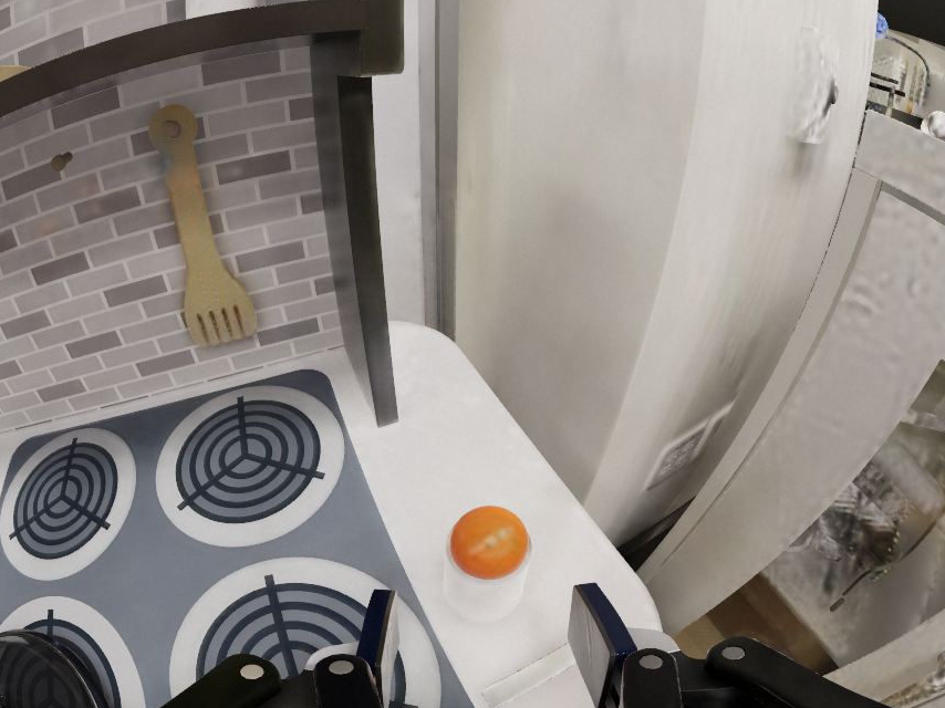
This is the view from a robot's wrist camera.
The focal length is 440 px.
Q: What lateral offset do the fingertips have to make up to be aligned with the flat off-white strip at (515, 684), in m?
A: right 0.013 meters
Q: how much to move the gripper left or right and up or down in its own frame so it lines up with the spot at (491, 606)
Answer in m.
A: right 0.004 meters, down 0.016 meters
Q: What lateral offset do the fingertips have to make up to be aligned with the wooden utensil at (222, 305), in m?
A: left 0.151 meters
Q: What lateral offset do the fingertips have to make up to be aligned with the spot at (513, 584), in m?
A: right 0.011 meters
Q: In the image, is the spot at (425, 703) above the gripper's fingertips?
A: no
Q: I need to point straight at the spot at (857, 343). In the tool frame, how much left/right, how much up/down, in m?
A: right 0.346 meters, up 0.078 meters
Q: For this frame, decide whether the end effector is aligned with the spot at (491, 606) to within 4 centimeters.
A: yes
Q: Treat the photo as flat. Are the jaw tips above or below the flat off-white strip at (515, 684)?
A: above
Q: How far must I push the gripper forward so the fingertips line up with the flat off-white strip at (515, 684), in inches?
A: 0.7 inches
